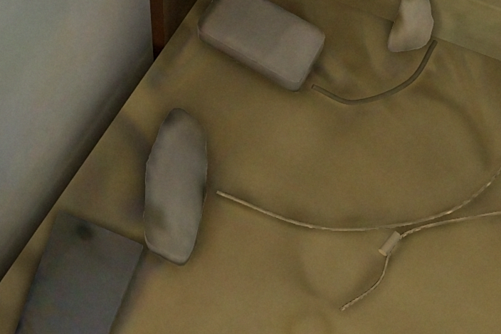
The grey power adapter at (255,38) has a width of 7.3 cm.
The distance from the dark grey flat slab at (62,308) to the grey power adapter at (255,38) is 33.0 cm.
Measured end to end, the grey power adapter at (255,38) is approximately 12.7 cm.
